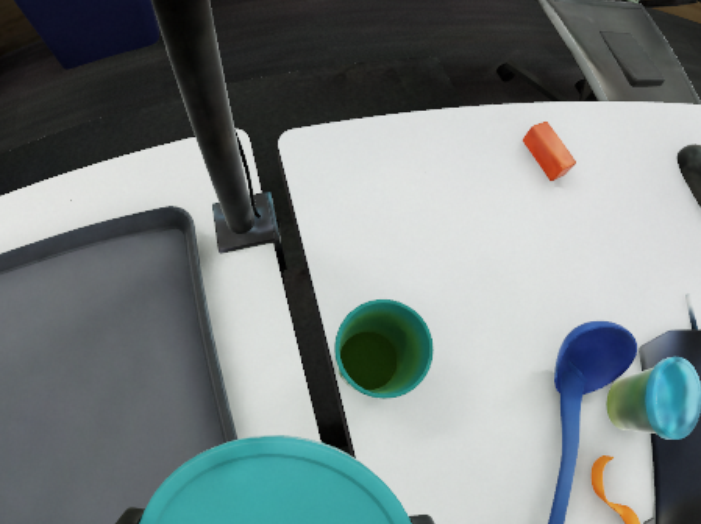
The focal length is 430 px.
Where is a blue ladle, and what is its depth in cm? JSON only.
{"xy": [594, 359], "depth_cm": 33.0}
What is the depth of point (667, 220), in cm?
39.9
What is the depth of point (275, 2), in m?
1.504
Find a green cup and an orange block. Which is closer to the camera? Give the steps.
Green cup: pixel (370, 356), depth ≈ 34.8 cm
Orange block: pixel (551, 150), depth ≈ 38.5 cm
Comparison: 34.8 < 38.5
Answer: green cup
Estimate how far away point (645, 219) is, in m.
0.398
